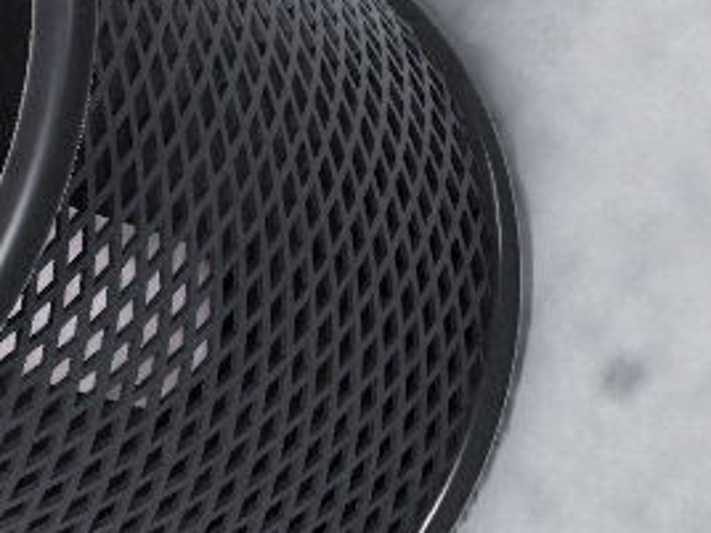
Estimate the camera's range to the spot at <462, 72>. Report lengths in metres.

about 0.606 meters

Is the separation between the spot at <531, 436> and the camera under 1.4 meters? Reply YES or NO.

YES

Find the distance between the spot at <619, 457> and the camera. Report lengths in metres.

about 0.594 meters

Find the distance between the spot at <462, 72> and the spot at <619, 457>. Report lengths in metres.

about 0.040 meters

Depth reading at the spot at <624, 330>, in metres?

about 0.597 meters

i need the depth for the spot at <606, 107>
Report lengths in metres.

about 0.603 meters

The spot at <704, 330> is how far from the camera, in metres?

about 0.593 meters

